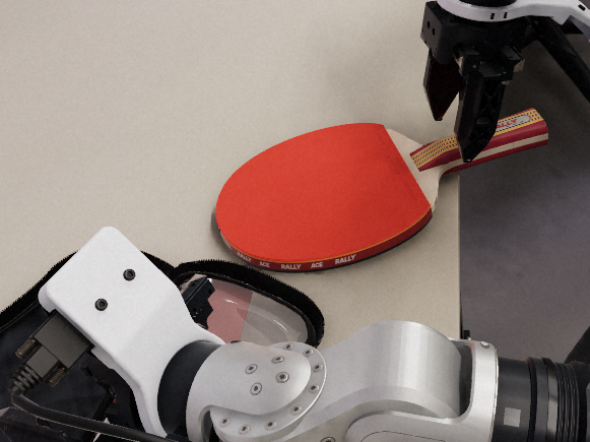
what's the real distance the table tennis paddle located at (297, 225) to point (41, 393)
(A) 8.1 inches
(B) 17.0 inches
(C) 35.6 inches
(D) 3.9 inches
A
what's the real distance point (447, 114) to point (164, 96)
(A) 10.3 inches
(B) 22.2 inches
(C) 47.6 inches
A
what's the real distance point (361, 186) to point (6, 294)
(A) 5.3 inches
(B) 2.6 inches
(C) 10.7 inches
C
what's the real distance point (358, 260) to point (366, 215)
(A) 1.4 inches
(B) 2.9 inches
A
